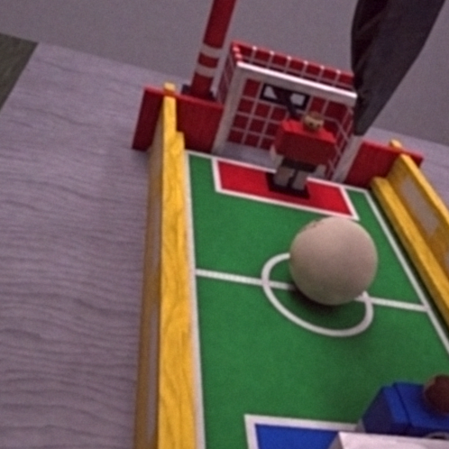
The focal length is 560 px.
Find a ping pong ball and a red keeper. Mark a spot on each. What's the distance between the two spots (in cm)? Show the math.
Ping pong ball: pixel (334, 255), depth ≈ 23.7 cm
Red keeper: pixel (294, 142), depth ≈ 31.9 cm
Difference in the image plane ≈ 6.0 cm
Depth difference = 31.9 - 23.7 = 8.2 cm
Total distance = √(difference in the image plane² + depth difference²) = √(6.0² + 8.2²) = 10.2 cm
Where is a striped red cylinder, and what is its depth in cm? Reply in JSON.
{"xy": [209, 42], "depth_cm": 32.1}
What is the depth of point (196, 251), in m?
0.26
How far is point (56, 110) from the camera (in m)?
0.35
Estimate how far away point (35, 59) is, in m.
0.41
